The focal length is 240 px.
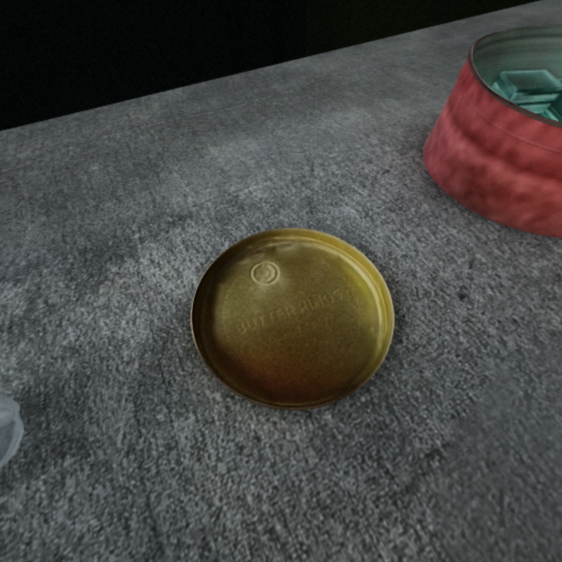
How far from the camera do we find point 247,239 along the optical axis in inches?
8.95

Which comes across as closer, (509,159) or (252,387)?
(252,387)

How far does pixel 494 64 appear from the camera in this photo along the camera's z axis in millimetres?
318

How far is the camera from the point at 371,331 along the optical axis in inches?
7.49

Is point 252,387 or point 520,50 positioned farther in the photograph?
point 520,50

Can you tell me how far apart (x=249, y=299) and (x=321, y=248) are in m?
0.085

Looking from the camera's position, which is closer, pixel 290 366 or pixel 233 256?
pixel 290 366

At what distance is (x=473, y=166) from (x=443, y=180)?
3.3 cm

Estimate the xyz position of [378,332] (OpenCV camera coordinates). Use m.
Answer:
(0.076, 0.042, 0.191)

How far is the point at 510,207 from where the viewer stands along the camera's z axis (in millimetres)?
243

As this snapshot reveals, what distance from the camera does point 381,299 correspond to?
201 mm

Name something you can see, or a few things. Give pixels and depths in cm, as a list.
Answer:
- gold tin lid (269, 309): 20.1 cm
- green glass square (519, 82): 30.6 cm

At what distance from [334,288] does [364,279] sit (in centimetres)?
2.8

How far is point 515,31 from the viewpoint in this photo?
0.974 ft

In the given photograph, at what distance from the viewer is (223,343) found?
18.4 cm

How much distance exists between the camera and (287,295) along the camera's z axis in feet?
0.683

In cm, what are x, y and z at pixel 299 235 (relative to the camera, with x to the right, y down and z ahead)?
(1.7, -4.0, 23.6)

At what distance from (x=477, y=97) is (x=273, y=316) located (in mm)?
260
